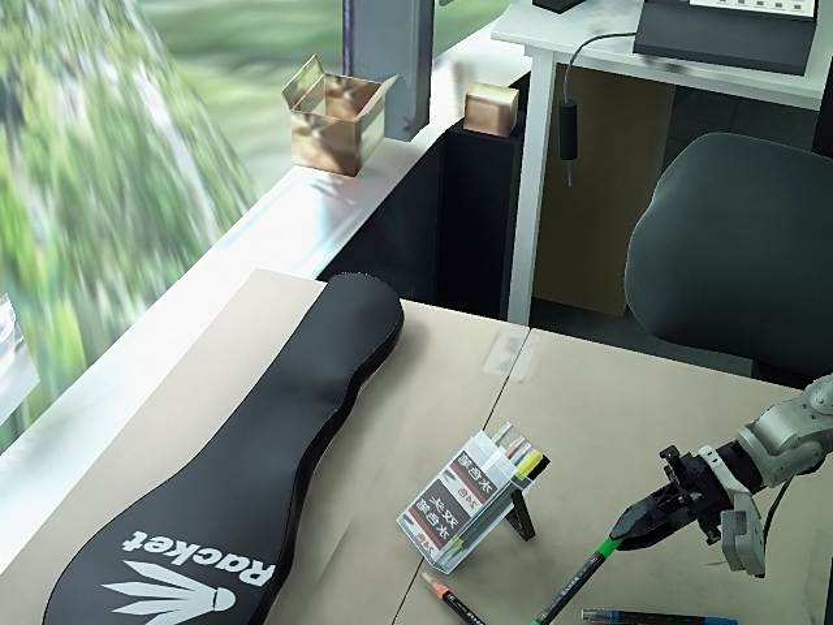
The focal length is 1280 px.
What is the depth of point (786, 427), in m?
1.13
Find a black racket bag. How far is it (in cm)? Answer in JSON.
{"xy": [263, 458], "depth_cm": 137.6}
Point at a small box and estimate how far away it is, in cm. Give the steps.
Position in the image: (493, 116)
Edges: (464, 104), (516, 114)
Apparent size = sqrt((516 - 464)^2 + (114 - 104)^2) = 53 px
True size: about 10.8 cm
Distance from the camera = focal length * true size / apparent size = 1280 * 10.8 / 53 = 260.8 cm
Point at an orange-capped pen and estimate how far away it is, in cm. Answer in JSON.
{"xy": [475, 620], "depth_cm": 124.5}
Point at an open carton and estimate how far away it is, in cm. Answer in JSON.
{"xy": [345, 110], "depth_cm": 258.4}
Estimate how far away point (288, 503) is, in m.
1.32
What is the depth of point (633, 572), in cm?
131.7
